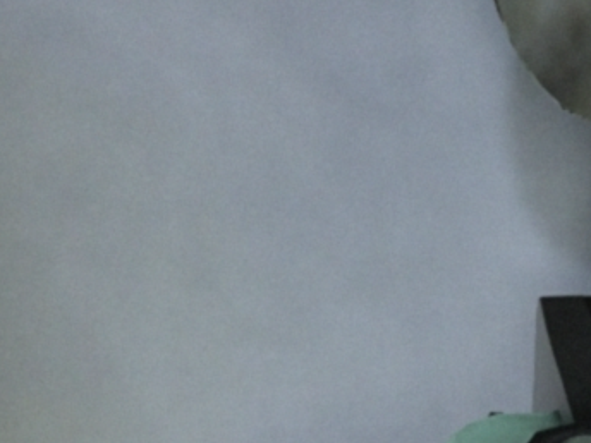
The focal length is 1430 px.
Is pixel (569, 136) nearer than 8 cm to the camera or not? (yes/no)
no

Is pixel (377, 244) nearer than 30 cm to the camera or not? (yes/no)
yes

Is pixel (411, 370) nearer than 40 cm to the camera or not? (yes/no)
yes

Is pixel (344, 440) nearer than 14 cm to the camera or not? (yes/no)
no

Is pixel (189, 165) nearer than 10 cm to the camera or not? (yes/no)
no

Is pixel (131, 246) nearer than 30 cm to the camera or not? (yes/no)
yes

